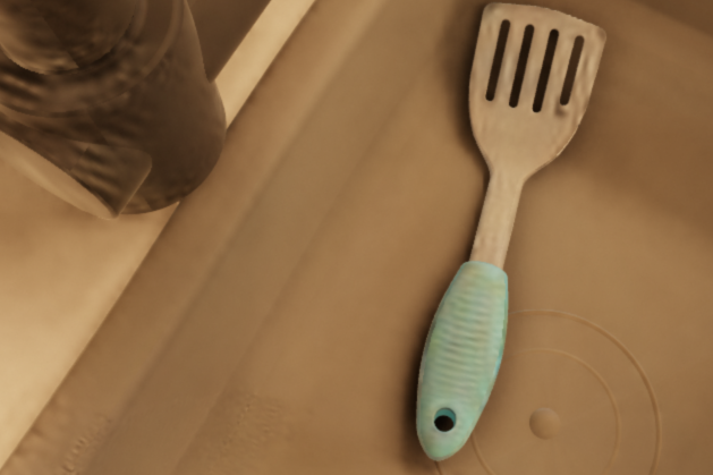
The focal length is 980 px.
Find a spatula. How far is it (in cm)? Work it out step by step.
Location: (507, 142)
Endpoints: (425, 453), (549, 9)
Apparent size = √((549 − 425)² + (453 − 9)²) = 461 px
True size ≈ 12.5 cm
Depth = focal length × true size ÷ apparent size = 980 × 12.5 ÷ 461 = 26.6 cm
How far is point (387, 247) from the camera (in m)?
0.273
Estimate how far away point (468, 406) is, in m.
0.246
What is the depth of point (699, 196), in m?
0.279
